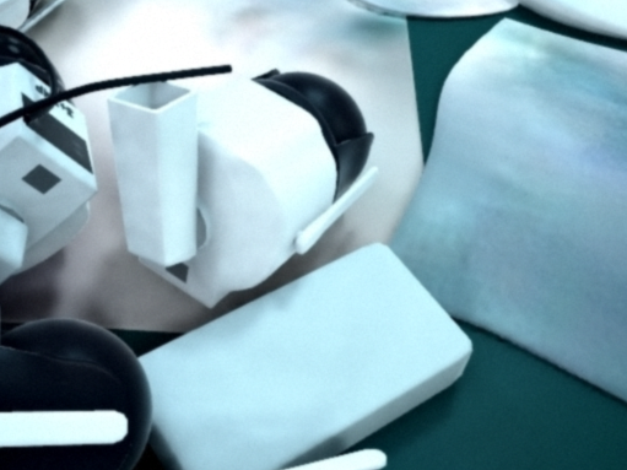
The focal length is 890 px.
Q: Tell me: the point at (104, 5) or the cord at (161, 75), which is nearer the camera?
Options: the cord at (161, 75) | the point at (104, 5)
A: the cord at (161, 75)
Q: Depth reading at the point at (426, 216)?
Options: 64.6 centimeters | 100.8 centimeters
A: 64.6 centimeters
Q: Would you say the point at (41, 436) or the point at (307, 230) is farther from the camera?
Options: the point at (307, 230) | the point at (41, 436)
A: the point at (307, 230)
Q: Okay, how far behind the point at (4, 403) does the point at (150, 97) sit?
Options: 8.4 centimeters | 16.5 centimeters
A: 8.4 centimeters
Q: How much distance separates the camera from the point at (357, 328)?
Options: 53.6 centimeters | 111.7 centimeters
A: 53.6 centimeters
